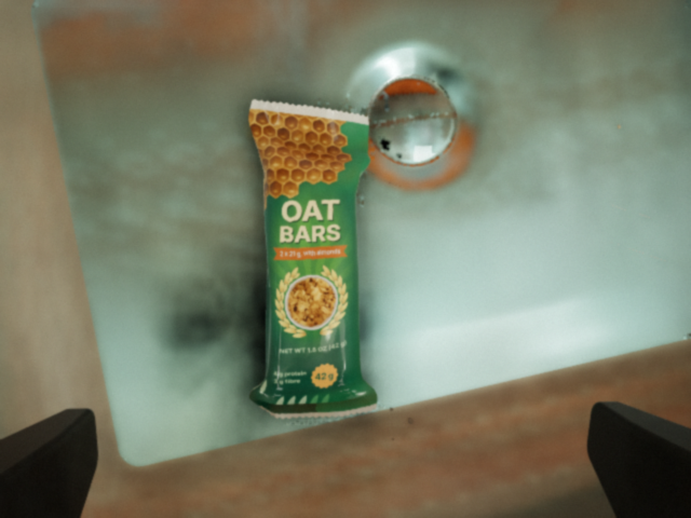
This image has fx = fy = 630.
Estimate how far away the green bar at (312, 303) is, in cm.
27.8
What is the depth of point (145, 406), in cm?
28.0
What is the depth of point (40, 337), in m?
0.268
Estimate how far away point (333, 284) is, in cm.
26.8
